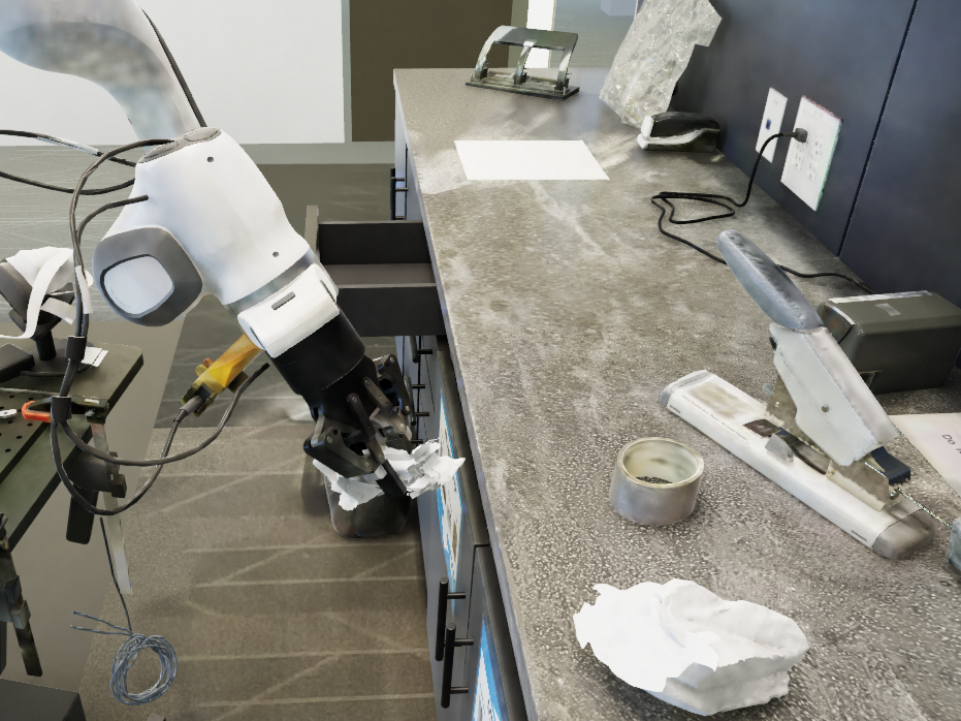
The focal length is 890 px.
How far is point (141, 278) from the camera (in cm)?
71.9
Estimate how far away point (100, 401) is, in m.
1.065
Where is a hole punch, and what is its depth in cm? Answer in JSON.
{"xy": [488, 80], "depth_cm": 218.4}
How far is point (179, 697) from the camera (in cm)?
170.0
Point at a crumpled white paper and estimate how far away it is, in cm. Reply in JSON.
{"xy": [675, 630], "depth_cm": 64.5}
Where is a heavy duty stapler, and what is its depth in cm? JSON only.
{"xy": [823, 413], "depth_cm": 87.0}
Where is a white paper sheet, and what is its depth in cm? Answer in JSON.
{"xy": [548, 159], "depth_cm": 173.8}
